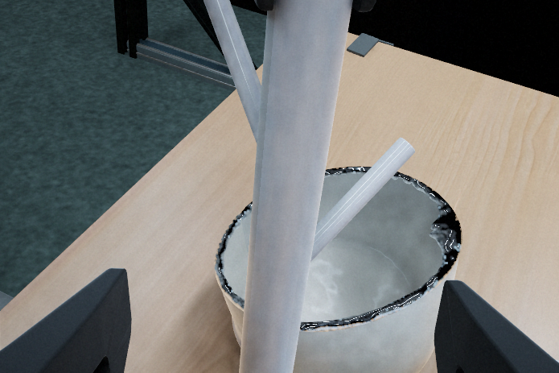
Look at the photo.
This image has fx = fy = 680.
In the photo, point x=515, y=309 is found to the right of the gripper.
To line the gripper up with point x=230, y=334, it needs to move 39 mm left.
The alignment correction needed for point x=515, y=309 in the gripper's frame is 140 mm right and 226 mm down.
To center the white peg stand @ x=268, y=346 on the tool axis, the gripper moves 9 mm left and 92 mm down.
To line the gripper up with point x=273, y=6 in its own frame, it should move 3 mm left and 34 mm up.
